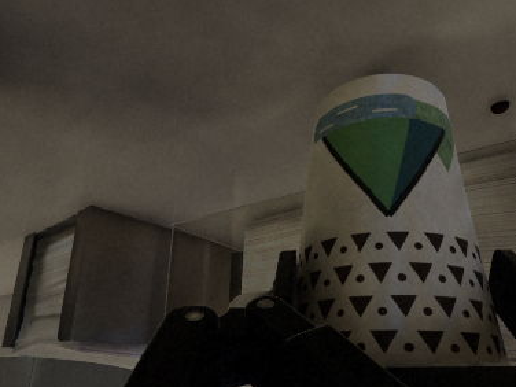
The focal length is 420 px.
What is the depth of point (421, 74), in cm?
20.2
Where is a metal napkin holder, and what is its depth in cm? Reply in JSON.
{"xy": [115, 298], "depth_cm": 35.4}
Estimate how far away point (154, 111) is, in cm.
22.9
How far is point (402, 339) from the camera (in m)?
0.124
